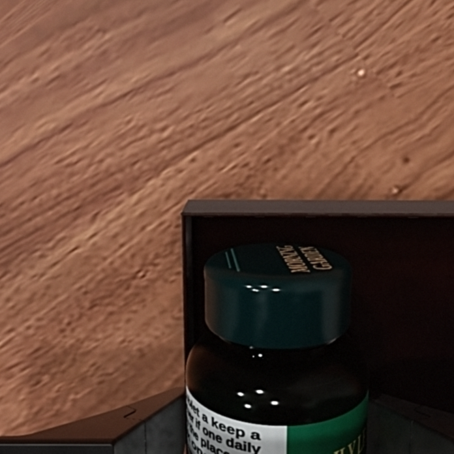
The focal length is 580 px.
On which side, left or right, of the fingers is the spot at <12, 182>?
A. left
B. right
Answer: A
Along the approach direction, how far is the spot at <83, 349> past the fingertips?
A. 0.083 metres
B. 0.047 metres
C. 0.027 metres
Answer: C
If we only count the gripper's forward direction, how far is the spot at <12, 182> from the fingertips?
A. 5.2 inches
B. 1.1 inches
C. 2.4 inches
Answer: B
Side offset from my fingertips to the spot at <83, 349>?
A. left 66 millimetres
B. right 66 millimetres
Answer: A
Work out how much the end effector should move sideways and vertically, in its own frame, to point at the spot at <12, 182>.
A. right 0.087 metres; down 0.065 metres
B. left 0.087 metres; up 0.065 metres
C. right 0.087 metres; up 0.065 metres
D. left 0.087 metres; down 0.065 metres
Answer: B
